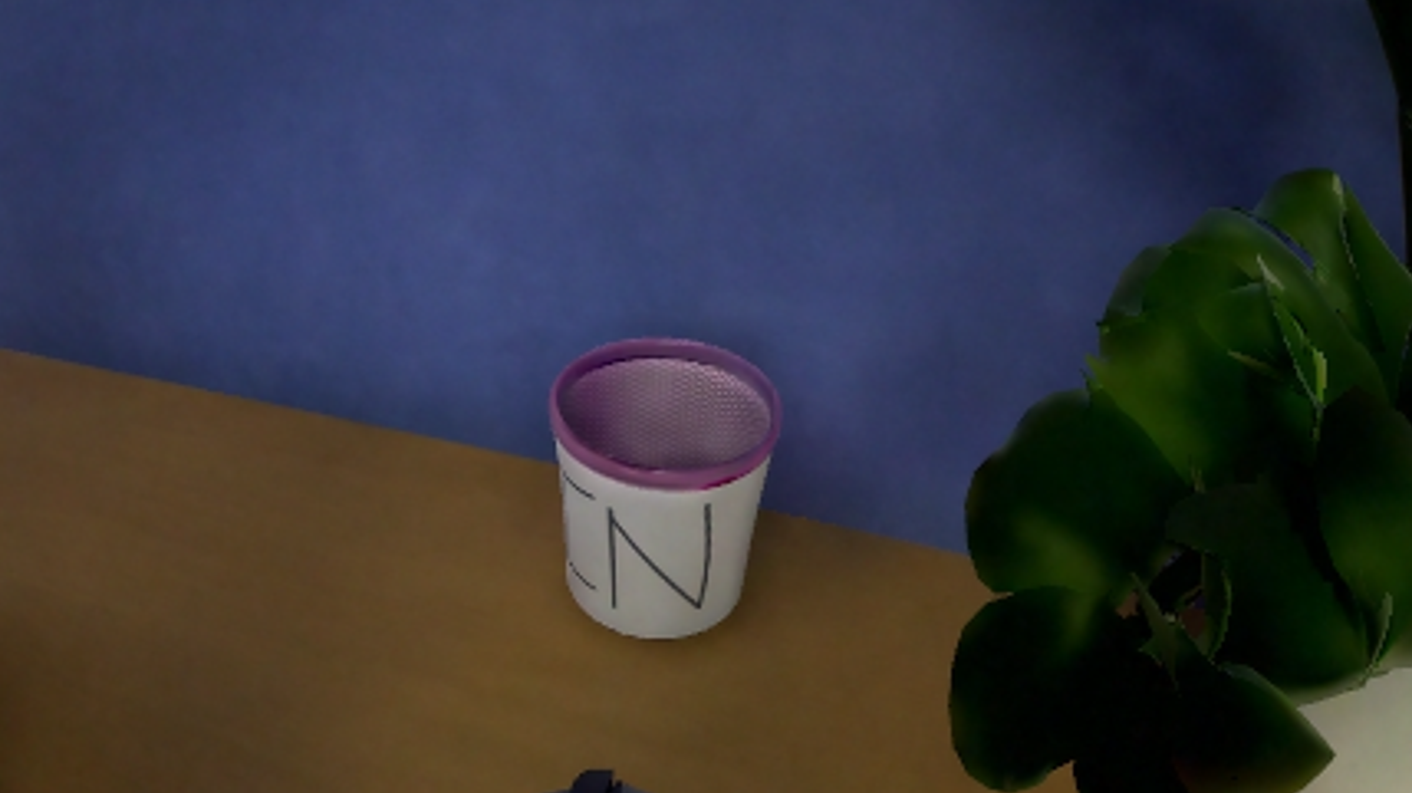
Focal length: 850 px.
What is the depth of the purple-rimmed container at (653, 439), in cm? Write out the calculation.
Physical size ≈ 12.5 cm
Edge pixels: (666, 338), (666, 638)
Size in the image = 638 - 338 = 300 px
Depth = focal length × physical size / size in the image = 850 × 12.5 / 300 = 35.4 cm
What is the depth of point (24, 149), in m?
0.407
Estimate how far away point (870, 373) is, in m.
0.353
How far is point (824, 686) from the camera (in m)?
0.339
